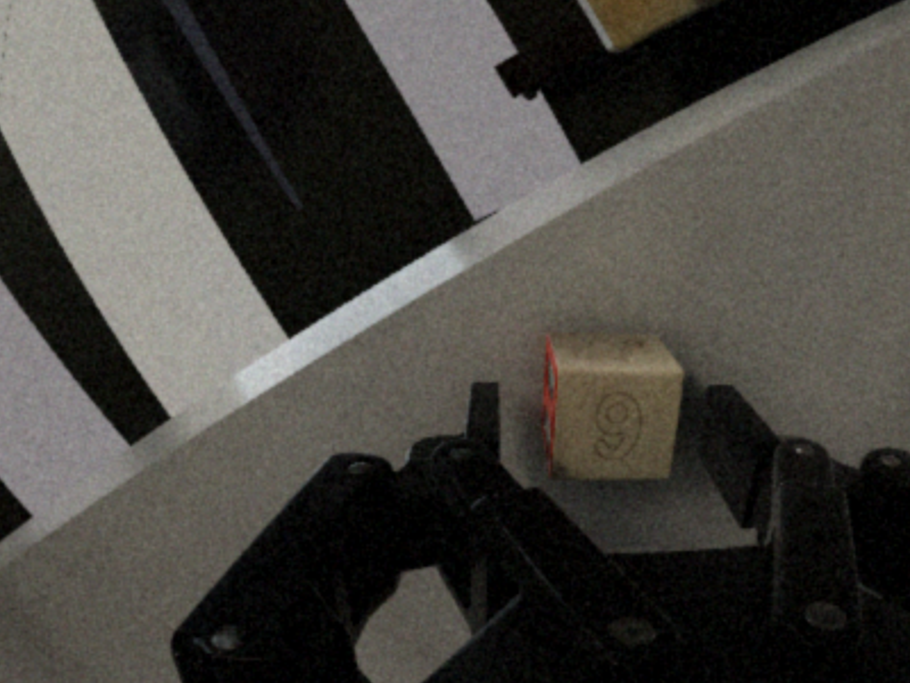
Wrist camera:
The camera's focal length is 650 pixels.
Question: Is the surface at (435, 395) or the surface at (902, 60) nearer my end effector?
[A] the surface at (902, 60)
[B] the surface at (435, 395)
Answer: B

Question: Give me the in-plane correction for aiming the gripper at the surface at (822, 415).
[A] right by 7.4 centimetres / down by 0.8 centimetres
[B] left by 7.4 centimetres / down by 0.8 centimetres
Answer: A

Question: Along the tool's pointing axis, how far past the tip is the surface at (822, 415) (centimeters)?
Answer: 1.2 centimetres

